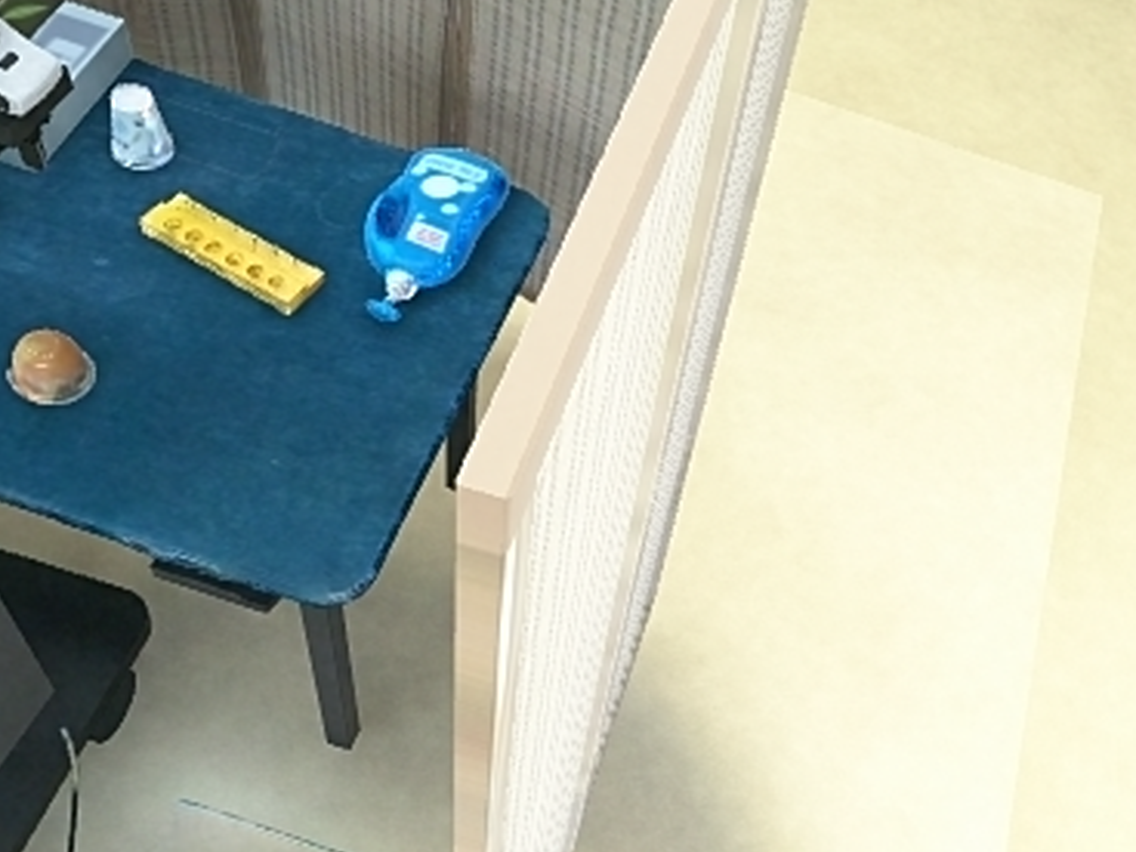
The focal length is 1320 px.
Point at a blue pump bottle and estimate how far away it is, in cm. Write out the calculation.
Location: (418, 254)
Opposite edges: (381, 194), (463, 265)
Span in the image = √((463 − 381)² + (265 − 194)²) = 108 px
Physical span ≈ 14.6 cm
Distance from the camera = focal length × physical span ÷ span in the image = 1320 × 14.6 ÷ 108 = 178.4 cm
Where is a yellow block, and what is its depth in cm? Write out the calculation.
Location: (177, 229)
Opposite edges: (154, 209), (308, 296)
Span in the image = √((308 − 154)² + (296 − 209)²) = 177 px
Physical span ≈ 23.0 cm
Distance from the camera = focal length × physical span ÷ span in the image = 1320 × 23.0 ÷ 177 = 171.5 cm
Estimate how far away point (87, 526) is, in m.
1.480
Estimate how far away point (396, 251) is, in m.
1.692
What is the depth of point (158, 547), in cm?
147.8
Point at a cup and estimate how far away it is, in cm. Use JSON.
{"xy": [38, 368], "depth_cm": 151.0}
